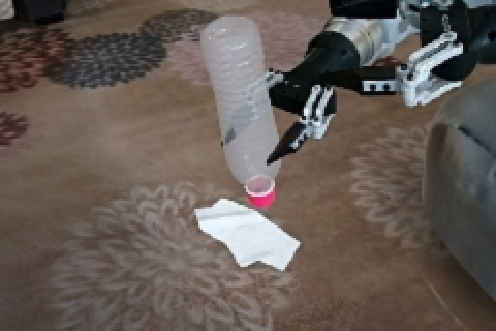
Operator: Looking at the translucent plastic bottle near (249, 158), how wide is it?
(1) 3.0 cm
(2) 1.7 cm
(3) 5.4 cm
(4) 9.6 cm
Robot: (3) 5.4 cm
Operator: Could you estimate how far the white paper sheet near (228, 222) is from the camera?
(1) 109.2 cm
(2) 302.0 cm
(3) 181.6 cm
Robot: (1) 109.2 cm
Operator: Find the distance between the translucent plastic bottle near (249, 158) and the camera.
(1) 56.8 cm
(2) 36.3 cm
Robot: (1) 56.8 cm
